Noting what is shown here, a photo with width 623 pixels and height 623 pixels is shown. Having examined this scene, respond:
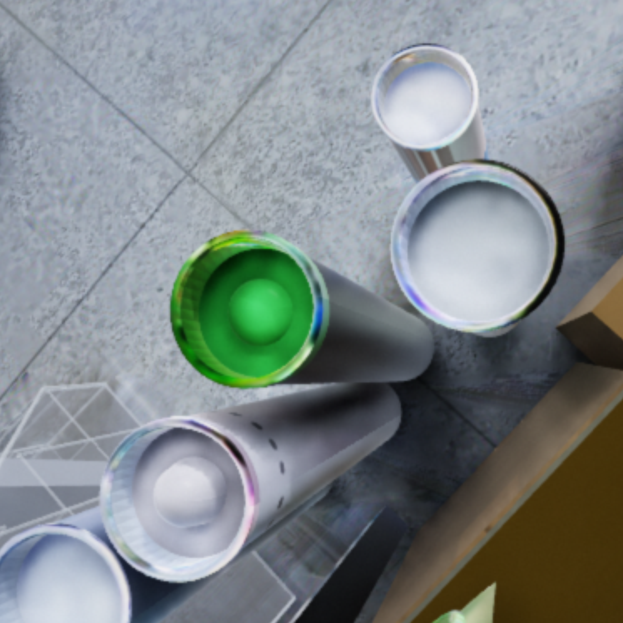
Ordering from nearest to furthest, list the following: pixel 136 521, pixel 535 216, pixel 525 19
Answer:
1. pixel 535 216
2. pixel 136 521
3. pixel 525 19

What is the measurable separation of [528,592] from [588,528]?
0.040 m

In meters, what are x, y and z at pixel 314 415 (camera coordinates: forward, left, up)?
(0.437, -0.003, -0.061)

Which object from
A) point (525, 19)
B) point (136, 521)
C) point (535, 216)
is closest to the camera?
point (535, 216)

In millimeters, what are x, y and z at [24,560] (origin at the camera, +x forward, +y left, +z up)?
(363, 132, -116)

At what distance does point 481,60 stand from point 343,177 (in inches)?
6.72

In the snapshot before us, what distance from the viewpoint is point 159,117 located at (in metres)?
0.771

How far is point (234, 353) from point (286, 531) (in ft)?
1.396

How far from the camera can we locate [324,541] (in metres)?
0.705

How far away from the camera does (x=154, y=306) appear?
2.501 ft

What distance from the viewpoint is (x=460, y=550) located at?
0.383 m

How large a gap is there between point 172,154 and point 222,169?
0.181ft

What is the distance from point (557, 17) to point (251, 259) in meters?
0.490

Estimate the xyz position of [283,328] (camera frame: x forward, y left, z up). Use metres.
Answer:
(0.328, 0.012, -0.007)

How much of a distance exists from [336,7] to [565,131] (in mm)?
253

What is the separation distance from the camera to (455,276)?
0.310 m

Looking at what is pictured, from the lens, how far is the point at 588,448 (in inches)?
12.79

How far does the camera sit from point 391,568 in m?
0.687

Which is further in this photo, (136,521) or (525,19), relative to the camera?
(525,19)

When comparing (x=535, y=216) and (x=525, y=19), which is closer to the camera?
(x=535, y=216)

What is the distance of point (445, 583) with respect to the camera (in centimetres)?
34.3

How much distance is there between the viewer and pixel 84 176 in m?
0.789
